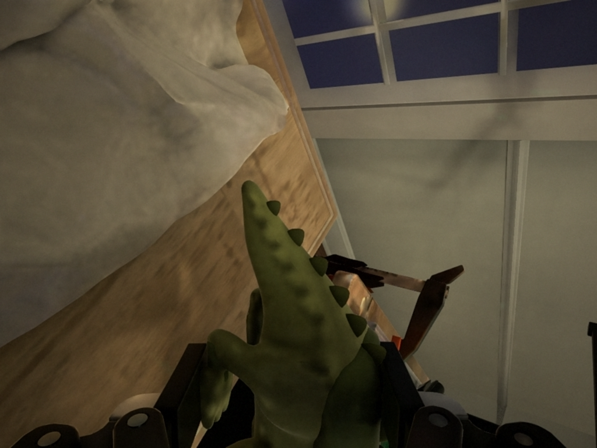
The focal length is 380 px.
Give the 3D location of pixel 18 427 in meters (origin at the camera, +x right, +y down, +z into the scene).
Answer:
(-0.092, 0.067, 0.124)

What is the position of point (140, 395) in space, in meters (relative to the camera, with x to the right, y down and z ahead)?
(-0.047, 0.051, 0.113)

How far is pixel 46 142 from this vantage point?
0.304 feet

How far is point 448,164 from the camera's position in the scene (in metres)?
1.359

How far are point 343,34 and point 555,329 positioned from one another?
1552 mm

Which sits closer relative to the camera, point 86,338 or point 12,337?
point 12,337

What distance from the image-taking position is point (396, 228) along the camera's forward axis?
173.7 cm

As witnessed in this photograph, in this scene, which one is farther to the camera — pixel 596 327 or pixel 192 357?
pixel 596 327

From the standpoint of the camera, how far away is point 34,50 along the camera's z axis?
0.314 feet

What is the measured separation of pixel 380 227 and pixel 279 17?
984 millimetres

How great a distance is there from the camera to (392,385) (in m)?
0.114

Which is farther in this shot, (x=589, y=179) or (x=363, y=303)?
(x=589, y=179)

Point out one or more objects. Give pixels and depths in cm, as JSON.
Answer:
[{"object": "green toy", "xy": [327, 346], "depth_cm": 11.7}]

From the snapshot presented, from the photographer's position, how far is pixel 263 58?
0.197 m

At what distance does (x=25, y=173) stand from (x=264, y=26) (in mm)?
149

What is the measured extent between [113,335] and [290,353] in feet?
0.248

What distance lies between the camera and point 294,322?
120mm

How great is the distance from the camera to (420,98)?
48.27 inches
